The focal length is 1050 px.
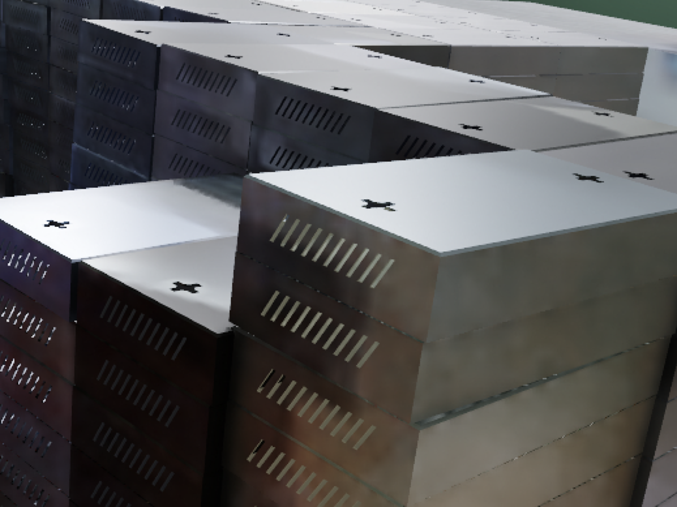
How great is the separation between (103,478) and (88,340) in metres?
0.06

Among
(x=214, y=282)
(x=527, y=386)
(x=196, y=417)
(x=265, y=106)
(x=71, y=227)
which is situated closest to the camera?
(x=527, y=386)

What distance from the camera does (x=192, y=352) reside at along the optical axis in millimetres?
387

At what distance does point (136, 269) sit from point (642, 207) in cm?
20.3

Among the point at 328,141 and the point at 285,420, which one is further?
the point at 328,141

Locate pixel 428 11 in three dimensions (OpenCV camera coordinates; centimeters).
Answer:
(10.5, -28.2, 121.9)

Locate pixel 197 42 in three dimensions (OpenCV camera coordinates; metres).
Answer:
(-0.092, -0.138, 0.685)

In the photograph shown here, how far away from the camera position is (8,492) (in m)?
0.51

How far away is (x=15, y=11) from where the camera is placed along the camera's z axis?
1091 mm

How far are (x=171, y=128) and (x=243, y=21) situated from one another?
237 mm

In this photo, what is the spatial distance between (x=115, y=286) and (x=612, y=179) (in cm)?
20.9

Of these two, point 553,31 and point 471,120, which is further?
point 553,31

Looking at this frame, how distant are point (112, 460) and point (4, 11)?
79.4 centimetres

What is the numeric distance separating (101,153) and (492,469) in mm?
435

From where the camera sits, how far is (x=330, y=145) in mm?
560

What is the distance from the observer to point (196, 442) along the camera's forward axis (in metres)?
0.39

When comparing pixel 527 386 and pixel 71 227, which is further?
pixel 71 227

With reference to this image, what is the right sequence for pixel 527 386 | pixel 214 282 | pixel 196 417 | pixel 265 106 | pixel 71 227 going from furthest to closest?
pixel 265 106
pixel 71 227
pixel 214 282
pixel 196 417
pixel 527 386

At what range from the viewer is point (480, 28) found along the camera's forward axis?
109.4cm

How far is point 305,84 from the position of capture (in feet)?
1.90

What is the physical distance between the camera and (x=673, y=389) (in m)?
0.44

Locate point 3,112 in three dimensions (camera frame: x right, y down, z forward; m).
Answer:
(-0.363, -0.153, 1.141)

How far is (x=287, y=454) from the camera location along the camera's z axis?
36.7 cm
